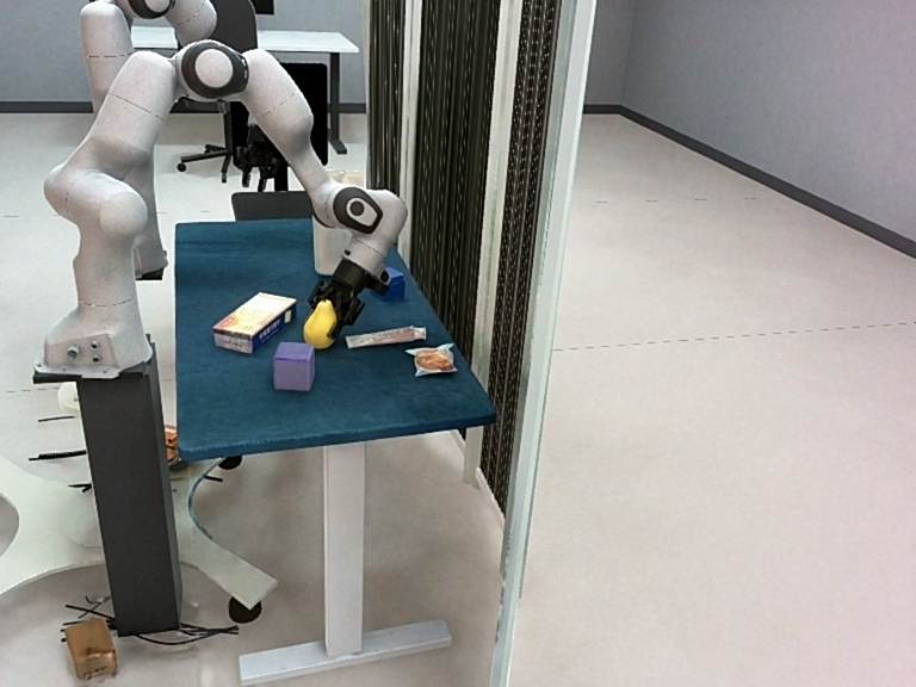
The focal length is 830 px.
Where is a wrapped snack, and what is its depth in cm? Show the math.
Location: (443, 364)
Edges: (415, 363), (453, 357)
Size in pixels = √((453 − 415)² + (363 − 357)²) = 38 px
True size ≈ 8.5 cm
Depth = focal length × true size ÷ size in pixels = 830 × 8.5 ÷ 38 = 185.7 cm
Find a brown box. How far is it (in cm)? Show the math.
Location: (87, 635)
Edges: (84, 621), (99, 676)
Size in pixels = √((99 − 84)² + (676 − 621)²) = 57 px
True size ≈ 13.7 cm
Depth = focal length × true size ÷ size in pixels = 830 × 13.7 ÷ 57 = 199.5 cm
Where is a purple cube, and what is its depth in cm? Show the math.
Location: (301, 375)
Edges: (294, 342), (294, 390)
Size in pixels = 390 − 342 = 48 px
True size ≈ 9.7 cm
Depth = focal length × true size ÷ size in pixels = 830 × 9.7 ÷ 48 = 167.7 cm
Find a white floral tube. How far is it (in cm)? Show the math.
Location: (366, 338)
Edges: (347, 344), (415, 332)
Size in pixels = √((415 − 347)² + (344 − 332)²) = 69 px
True size ≈ 15.3 cm
Depth = focal length × true size ÷ size in pixels = 830 × 15.3 ÷ 69 = 184.0 cm
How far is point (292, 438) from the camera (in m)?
1.520
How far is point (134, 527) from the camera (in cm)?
185.2
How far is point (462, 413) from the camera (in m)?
1.633
